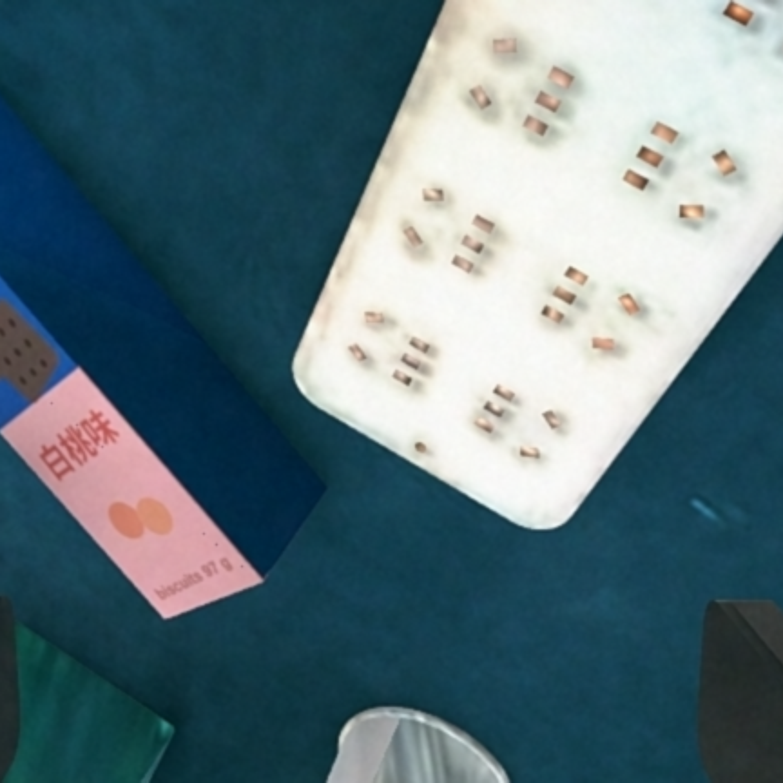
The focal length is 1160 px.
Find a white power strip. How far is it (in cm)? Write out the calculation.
Position in the image: (635, 231)
Edges: (426, 45), (745, 284)
Apparent span = √((745 - 426)² + (284 - 45)²) = 399 px
Physical span ≈ 9.2 cm
Depth = focal length × physical span / apparent span = 1160 × 9.2 / 399 = 26.7 cm
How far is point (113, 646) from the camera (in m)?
0.515
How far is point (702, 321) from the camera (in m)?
0.277
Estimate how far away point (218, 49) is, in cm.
32.8
